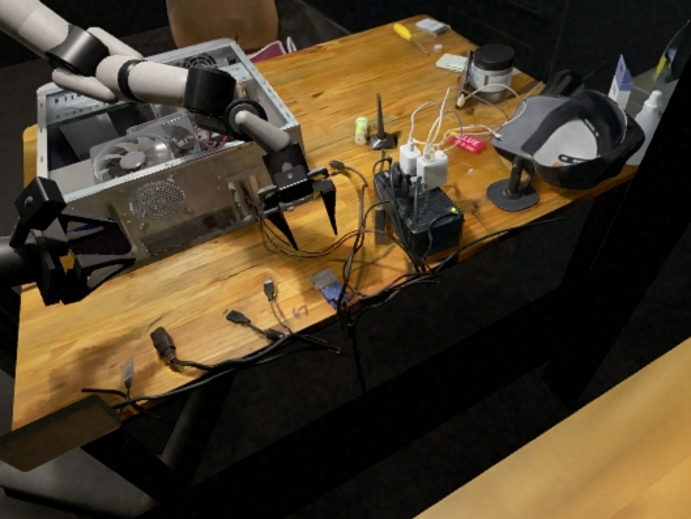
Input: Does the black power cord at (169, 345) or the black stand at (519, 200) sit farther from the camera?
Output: the black stand
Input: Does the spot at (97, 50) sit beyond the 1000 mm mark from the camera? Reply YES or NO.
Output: NO
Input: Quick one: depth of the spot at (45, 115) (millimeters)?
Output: ~845 mm
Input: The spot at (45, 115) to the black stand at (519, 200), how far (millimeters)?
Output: ~903 mm
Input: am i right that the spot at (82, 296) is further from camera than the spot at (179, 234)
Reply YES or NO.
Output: NO
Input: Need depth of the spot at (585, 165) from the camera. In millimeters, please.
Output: ~730 mm
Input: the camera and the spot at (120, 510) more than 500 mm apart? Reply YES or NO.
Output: YES
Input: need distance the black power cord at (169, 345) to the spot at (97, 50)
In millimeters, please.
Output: ~471 mm
